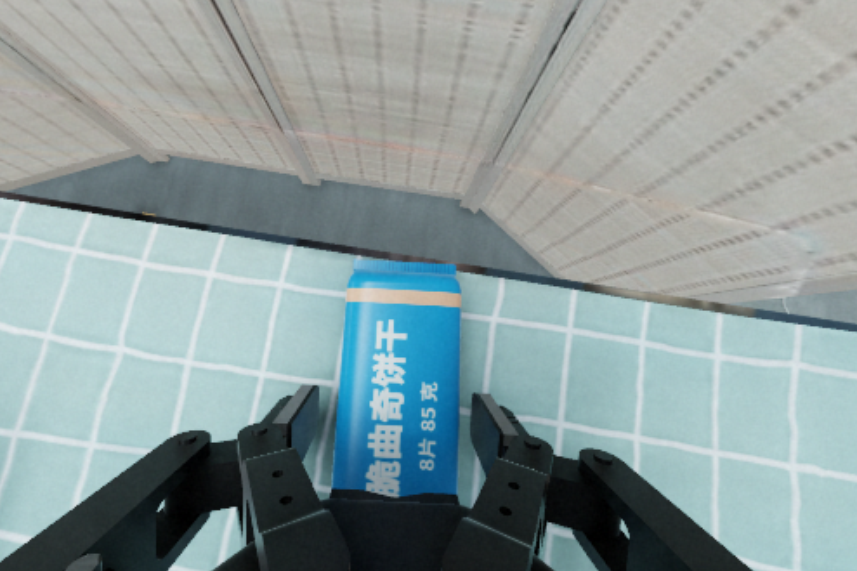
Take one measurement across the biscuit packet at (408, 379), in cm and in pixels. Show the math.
True size: about 5.0 cm
Opposite edges: (340, 375), (459, 382)
Apparent size = sqrt((459 - 340)^2 + (382 - 375)^2) = 119 px
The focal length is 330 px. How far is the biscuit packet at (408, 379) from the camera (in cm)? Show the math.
Depth = focal length * true size / apparent size = 330 * 5.0 / 119 = 13.9 cm
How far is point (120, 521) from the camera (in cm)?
6.6
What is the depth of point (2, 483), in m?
0.16
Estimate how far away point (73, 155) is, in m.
0.91
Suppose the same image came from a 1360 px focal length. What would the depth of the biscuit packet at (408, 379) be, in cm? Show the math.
Depth = focal length * true size / apparent size = 1360 * 5.0 / 119 = 57.1 cm
